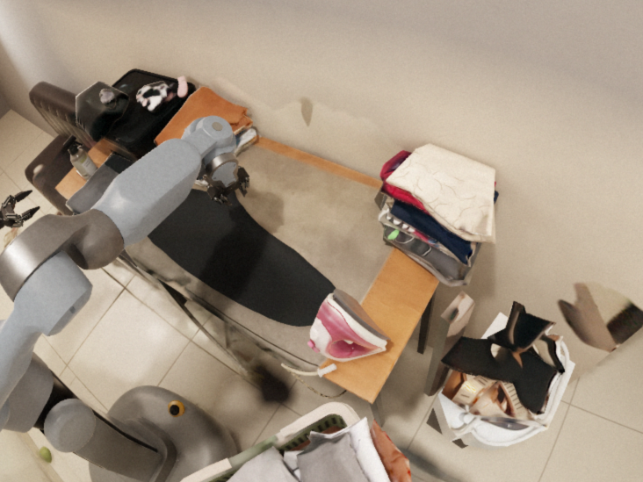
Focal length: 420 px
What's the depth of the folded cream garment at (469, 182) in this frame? approximately 28.8 in
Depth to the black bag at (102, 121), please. approximately 40.7 in
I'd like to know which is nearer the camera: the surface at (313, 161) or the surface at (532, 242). the surface at (532, 242)
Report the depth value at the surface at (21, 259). approximately 15.2 in
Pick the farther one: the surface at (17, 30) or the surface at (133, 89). the surface at (17, 30)
